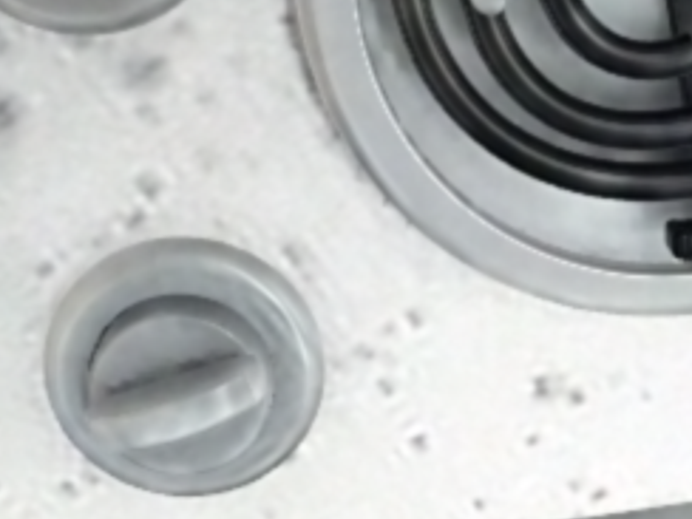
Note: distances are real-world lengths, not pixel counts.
distance from the point at x=599, y=242 to the point at x=239, y=194 is roughly 6.9 centimeters
In this image, the depth of the point at x=239, y=194 is roughly 21.4 centimeters.
As far as I can tell, the point at x=628, y=452 is 23.2 centimeters from the camera.
The point at x=452, y=63 appears at a camera distance of 18.6 centimeters.
The distance between the lens and the point at x=446, y=75 is 18.6 centimeters.
